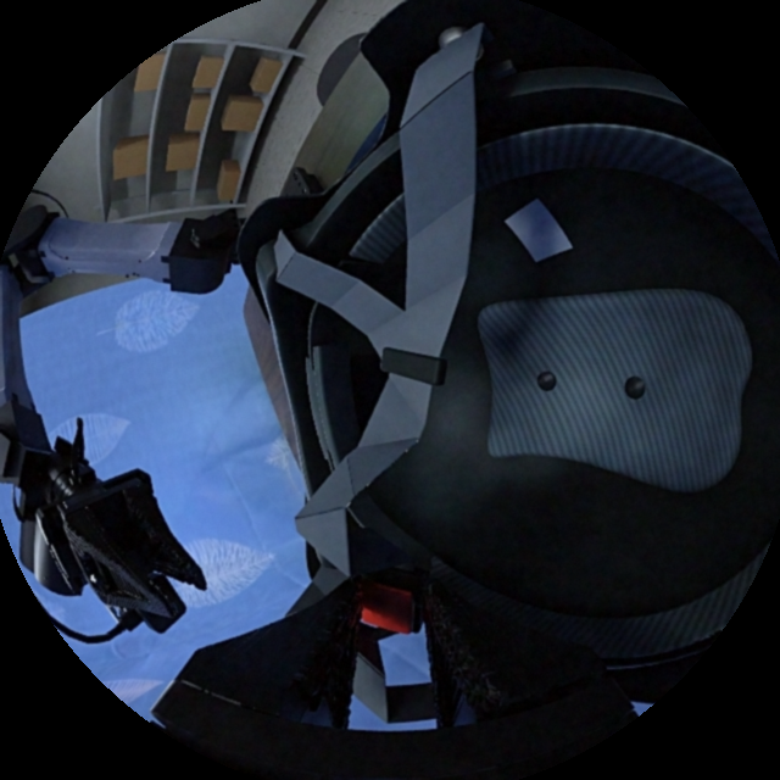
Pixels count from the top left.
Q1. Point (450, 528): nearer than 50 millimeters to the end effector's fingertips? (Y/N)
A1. N

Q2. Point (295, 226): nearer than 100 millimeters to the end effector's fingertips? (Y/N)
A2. N

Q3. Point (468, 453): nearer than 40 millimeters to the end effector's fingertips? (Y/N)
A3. N

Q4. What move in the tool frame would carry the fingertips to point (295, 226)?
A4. left by 42 millimeters / up by 149 millimeters / forward by 11 millimeters

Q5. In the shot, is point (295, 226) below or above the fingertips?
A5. above

